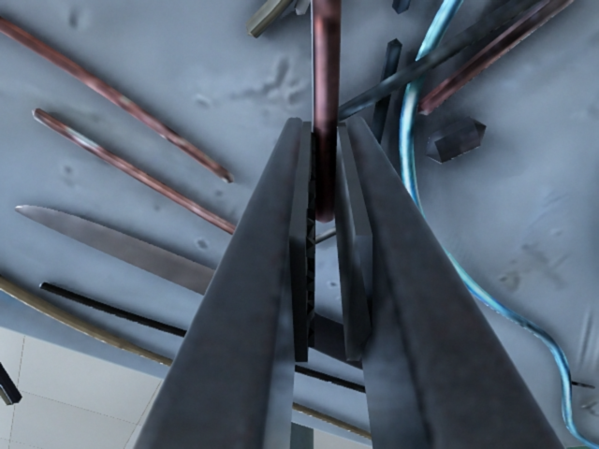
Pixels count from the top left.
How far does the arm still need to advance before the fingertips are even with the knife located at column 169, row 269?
~3.4 centimeters
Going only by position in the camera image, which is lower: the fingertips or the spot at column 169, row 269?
The spot at column 169, row 269
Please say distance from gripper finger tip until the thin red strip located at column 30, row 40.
~10.3 centimeters
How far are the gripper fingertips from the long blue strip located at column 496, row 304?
~12.0 centimeters
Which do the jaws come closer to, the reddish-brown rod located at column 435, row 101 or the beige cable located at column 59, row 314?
The reddish-brown rod
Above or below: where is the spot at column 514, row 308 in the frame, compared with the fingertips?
Below
